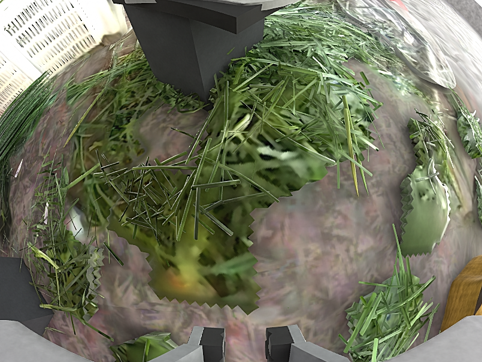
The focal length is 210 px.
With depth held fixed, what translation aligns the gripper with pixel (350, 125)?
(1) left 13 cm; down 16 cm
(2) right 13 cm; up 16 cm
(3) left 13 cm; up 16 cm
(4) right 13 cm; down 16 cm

2

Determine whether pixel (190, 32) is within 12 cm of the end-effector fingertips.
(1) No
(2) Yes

1

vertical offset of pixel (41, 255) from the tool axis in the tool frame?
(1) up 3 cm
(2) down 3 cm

2

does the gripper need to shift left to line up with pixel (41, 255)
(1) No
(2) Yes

2

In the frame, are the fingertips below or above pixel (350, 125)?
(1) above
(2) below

2

